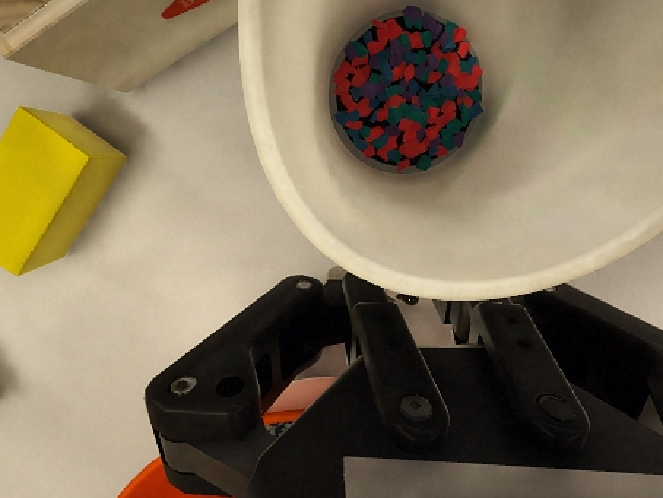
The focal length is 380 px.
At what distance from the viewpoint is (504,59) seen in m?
0.13

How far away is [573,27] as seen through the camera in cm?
9.6

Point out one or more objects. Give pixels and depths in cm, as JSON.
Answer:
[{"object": "yellow block", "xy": [46, 212], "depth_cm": 14.6}]

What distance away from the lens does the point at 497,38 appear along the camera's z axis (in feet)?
0.42

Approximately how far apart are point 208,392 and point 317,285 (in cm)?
4.8

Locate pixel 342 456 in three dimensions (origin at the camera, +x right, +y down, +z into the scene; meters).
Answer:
(0.002, 0.036, 0.066)

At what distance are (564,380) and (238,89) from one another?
0.15 metres

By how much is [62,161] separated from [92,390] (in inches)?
4.76

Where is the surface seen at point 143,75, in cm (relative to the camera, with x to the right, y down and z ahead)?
(-7.6, -7.0, 15.4)

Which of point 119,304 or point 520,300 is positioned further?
point 119,304

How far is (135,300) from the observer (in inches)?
7.25

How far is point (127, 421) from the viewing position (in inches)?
7.90

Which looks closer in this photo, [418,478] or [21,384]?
[418,478]

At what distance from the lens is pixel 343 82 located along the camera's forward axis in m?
0.14

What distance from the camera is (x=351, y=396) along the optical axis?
0.08 metres

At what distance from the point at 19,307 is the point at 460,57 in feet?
0.74

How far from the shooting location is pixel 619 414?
0.250 feet

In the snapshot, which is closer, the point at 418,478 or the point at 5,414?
the point at 418,478
